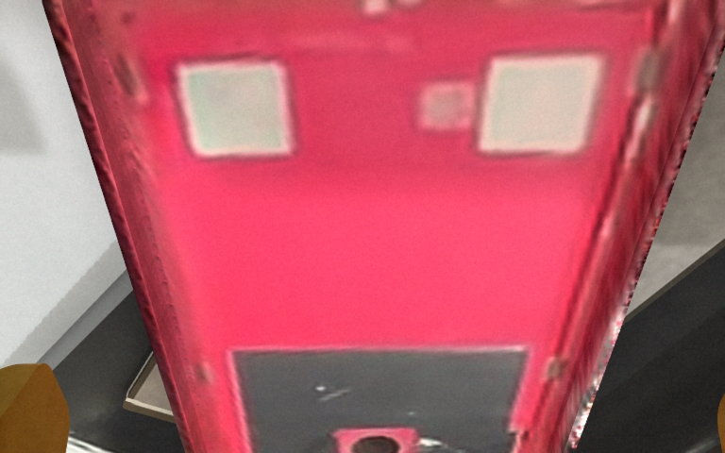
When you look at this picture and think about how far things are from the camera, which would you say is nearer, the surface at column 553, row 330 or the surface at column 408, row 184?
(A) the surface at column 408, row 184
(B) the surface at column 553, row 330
(A)
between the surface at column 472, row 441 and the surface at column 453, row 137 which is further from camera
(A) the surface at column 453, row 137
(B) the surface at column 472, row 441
(B)
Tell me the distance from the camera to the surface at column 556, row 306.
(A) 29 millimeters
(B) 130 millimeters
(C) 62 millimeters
(B)
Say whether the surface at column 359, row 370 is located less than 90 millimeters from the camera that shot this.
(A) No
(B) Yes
(A)
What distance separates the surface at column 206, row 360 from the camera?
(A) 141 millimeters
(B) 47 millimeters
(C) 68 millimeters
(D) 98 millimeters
(A)
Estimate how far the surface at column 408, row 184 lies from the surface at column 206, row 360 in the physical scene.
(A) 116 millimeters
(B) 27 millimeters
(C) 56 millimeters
(C)
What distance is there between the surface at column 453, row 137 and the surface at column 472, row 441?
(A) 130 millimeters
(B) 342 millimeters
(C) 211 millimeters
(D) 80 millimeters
(D)
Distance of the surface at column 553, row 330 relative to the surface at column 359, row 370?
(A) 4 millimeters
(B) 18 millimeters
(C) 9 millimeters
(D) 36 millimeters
(D)
